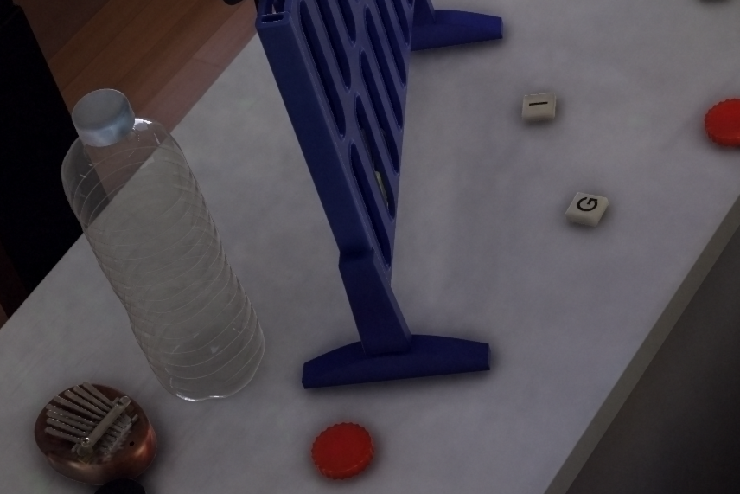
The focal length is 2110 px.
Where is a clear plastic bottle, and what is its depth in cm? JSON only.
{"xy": [195, 346], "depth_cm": 110.8}
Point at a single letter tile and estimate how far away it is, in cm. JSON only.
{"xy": [531, 106], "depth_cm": 123.6}
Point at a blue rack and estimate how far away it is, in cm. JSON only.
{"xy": [346, 30], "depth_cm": 107.4}
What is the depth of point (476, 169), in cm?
121.9
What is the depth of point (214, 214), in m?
1.25
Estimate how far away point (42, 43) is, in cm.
246.5
